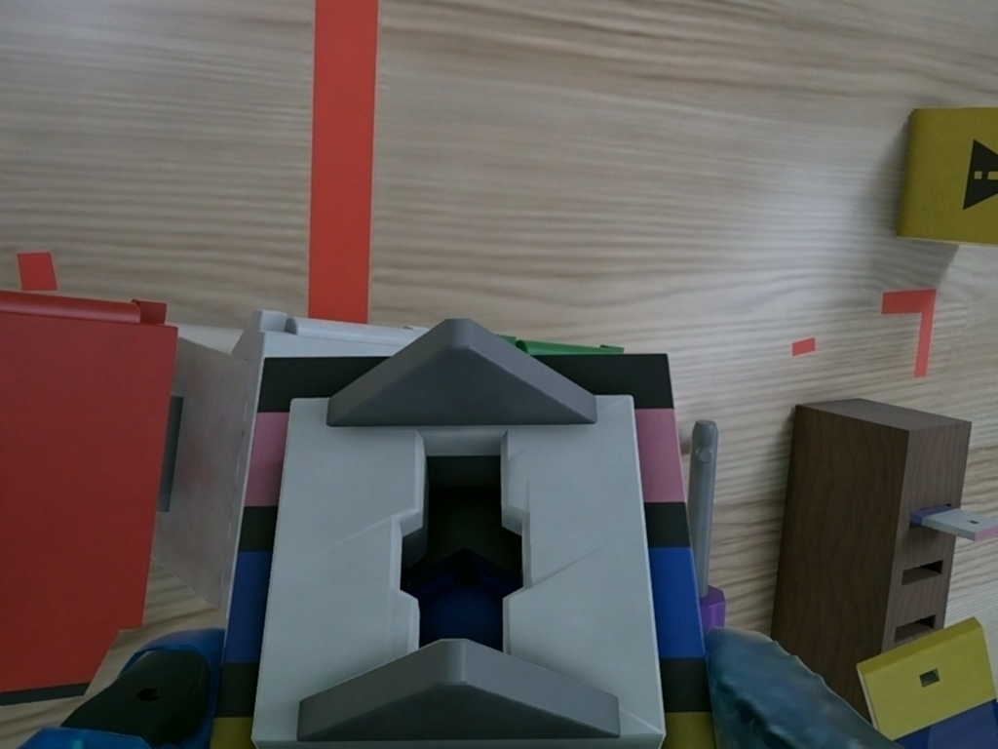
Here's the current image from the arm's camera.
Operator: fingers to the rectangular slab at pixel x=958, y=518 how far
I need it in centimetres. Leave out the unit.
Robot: 36.9
